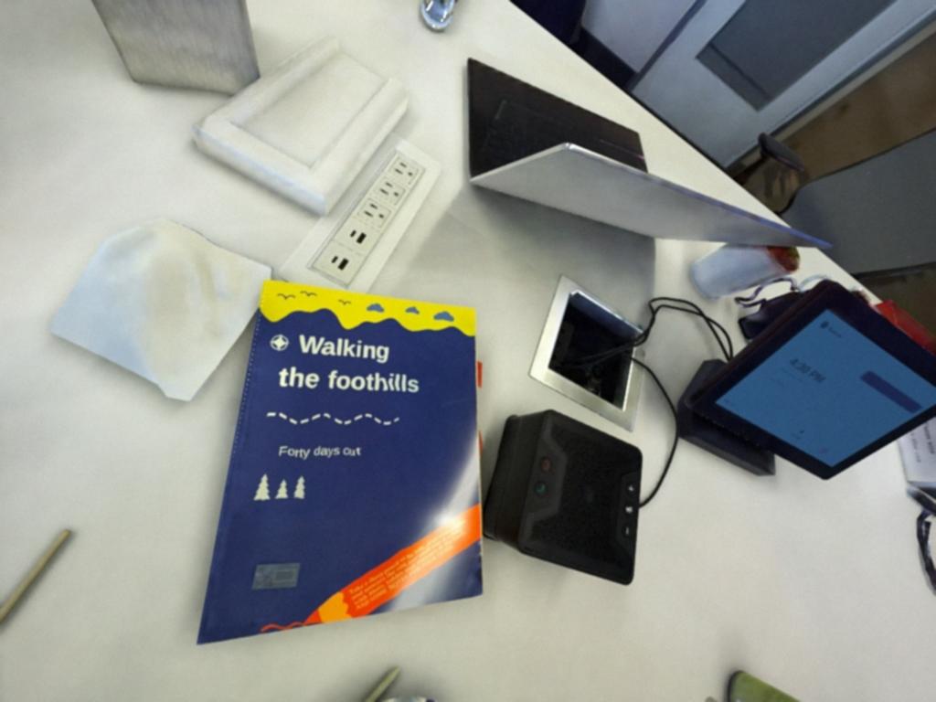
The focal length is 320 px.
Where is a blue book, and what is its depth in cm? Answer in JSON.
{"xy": [359, 378], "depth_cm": 26.4}
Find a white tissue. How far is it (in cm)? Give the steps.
Location: (187, 291)
Opposite edges: (125, 367), (199, 233)
Size in the image = √((199 − 125)² + (367 − 233)²) = 153 px
Real size ≈ 11.5 cm
Distance = focal length × real size / size in the image = 320 × 11.5 / 153 = 24.1 cm
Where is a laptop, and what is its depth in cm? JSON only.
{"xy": [565, 174], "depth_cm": 28.5}
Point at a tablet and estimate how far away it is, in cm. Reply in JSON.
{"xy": [838, 408], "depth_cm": 38.0}
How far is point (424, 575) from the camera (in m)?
0.239
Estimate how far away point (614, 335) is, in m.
0.483
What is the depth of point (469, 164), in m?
0.424
